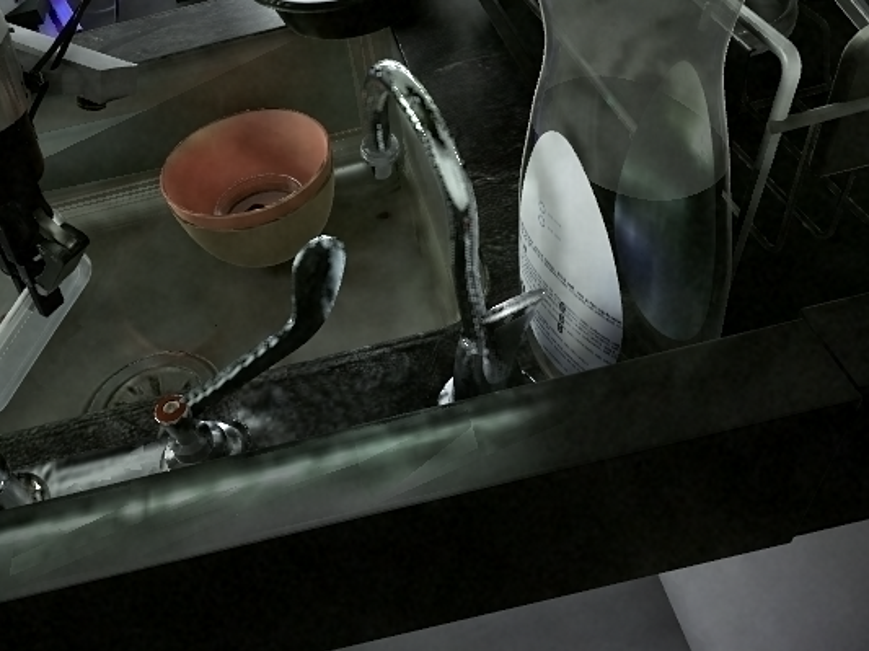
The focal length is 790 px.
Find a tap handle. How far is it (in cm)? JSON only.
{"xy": [180, 413], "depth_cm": 34.3}
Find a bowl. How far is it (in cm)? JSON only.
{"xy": [180, 183], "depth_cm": 70.4}
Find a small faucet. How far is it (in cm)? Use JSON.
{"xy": [476, 349], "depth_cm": 35.2}
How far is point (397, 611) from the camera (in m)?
0.311
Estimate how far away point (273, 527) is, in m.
0.257
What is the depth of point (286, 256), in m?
0.684
